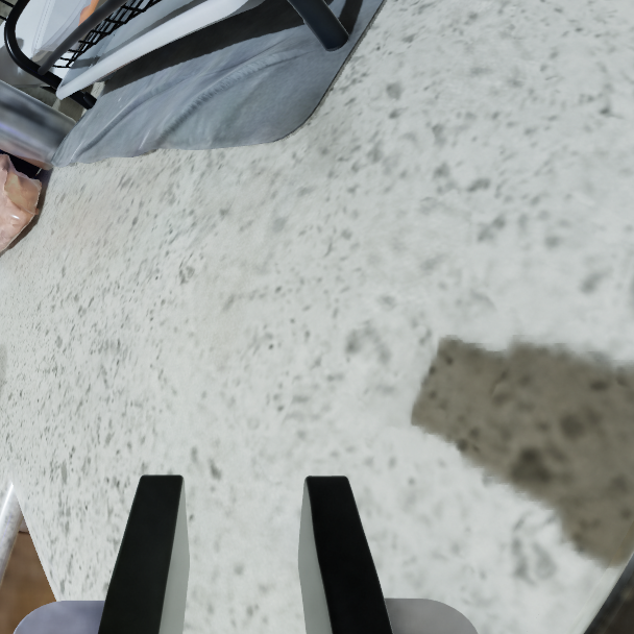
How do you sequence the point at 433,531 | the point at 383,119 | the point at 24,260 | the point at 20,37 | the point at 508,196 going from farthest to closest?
the point at 20,37, the point at 24,260, the point at 383,119, the point at 508,196, the point at 433,531

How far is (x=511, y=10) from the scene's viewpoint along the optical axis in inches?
6.51

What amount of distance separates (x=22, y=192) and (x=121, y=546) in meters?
0.56

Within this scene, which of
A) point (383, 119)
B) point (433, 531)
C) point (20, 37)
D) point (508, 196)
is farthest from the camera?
point (20, 37)

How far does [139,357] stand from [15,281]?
1.116 feet

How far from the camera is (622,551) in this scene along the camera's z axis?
0.09 meters

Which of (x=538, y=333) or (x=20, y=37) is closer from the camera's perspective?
(x=538, y=333)

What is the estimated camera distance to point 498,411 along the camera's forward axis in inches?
4.80

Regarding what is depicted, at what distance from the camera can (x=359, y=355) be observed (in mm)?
157

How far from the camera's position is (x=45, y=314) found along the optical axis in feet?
1.20

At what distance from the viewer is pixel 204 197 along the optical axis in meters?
0.26

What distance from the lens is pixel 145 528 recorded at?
0.207ft

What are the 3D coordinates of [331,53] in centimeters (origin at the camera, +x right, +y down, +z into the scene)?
(1.0, -12.8, 22.5)

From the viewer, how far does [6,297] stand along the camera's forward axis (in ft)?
1.58

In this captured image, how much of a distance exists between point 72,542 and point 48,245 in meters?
0.31

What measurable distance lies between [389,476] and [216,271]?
12.8 centimetres

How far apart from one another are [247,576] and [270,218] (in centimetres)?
14.1

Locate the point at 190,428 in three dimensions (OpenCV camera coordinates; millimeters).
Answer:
(-51, 45, 196)

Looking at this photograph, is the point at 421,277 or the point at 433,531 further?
the point at 421,277

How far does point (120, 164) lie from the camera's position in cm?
36.9

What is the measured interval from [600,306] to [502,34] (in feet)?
0.38

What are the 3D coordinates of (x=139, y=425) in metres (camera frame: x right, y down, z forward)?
(-0.082, 0.050, 0.220)

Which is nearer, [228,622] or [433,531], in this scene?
[433,531]
